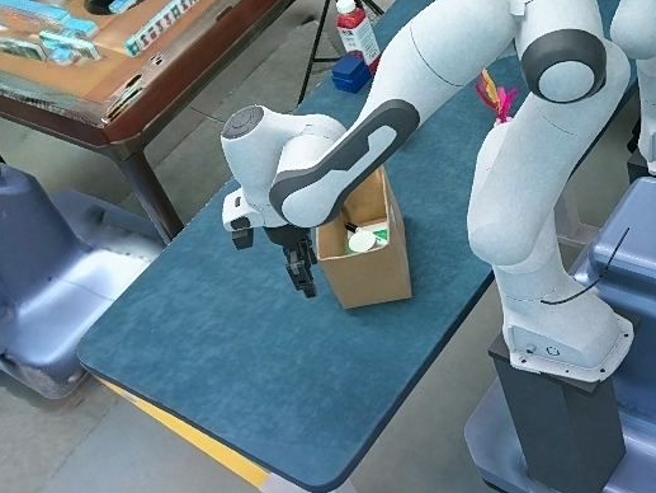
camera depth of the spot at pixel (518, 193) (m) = 1.49
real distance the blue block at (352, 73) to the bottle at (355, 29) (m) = 0.10
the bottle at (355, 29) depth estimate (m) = 2.41
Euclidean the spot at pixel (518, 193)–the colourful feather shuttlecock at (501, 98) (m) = 0.76
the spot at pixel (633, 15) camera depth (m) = 1.72
